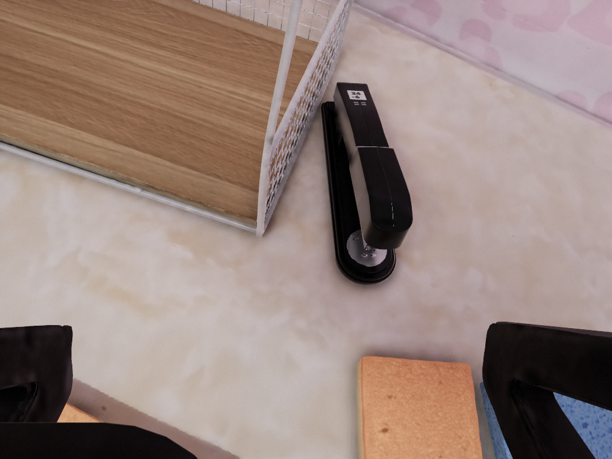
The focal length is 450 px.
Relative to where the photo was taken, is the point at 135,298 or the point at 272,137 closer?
the point at 272,137

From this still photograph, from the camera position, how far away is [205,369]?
26.1 cm

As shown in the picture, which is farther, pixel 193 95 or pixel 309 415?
pixel 193 95

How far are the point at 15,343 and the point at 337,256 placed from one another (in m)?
0.234

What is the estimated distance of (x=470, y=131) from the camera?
0.384m

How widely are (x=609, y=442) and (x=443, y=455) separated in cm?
10.5

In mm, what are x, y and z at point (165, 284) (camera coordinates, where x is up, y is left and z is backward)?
(-35, 88, -281)

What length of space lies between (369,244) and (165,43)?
0.239 meters

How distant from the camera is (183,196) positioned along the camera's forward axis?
296 millimetres

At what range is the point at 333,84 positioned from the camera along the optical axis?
38.6 cm

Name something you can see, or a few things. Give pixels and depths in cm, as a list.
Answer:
- black stapler (364, 165): 27.5 cm
- white wire shelf (343, 20): 35.4 cm

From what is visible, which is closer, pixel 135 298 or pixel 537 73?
pixel 135 298

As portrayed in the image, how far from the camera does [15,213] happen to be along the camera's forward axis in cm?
28.9

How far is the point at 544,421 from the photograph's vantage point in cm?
8.2

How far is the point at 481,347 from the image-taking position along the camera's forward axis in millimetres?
292

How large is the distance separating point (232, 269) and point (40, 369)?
20.5 centimetres

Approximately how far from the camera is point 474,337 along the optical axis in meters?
0.294

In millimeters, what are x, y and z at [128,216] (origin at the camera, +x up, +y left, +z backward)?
(9, 119, -300)
